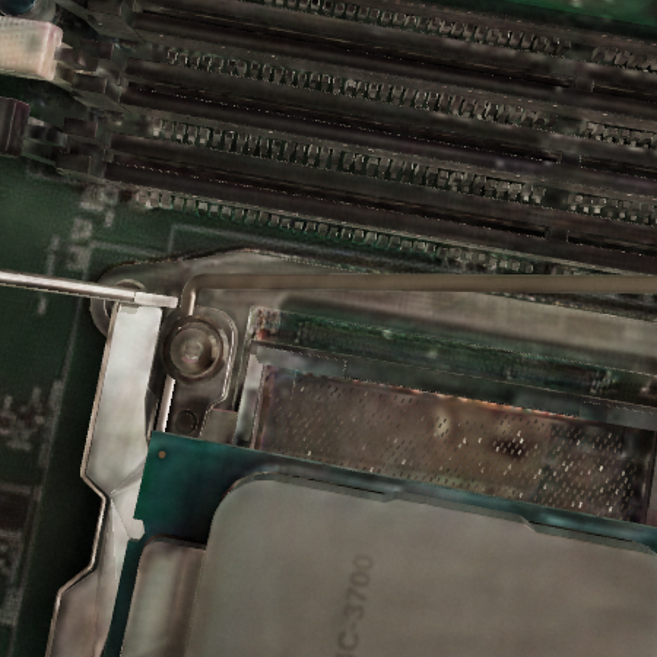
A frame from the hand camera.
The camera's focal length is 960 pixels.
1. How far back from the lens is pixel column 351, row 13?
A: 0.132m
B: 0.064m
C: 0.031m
A
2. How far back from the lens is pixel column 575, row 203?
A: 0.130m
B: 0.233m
A
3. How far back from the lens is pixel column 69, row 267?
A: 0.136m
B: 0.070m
A
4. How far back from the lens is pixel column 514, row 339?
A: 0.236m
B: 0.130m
B
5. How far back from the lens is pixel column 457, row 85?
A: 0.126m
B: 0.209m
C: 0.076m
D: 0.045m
A
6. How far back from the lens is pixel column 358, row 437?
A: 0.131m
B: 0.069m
A
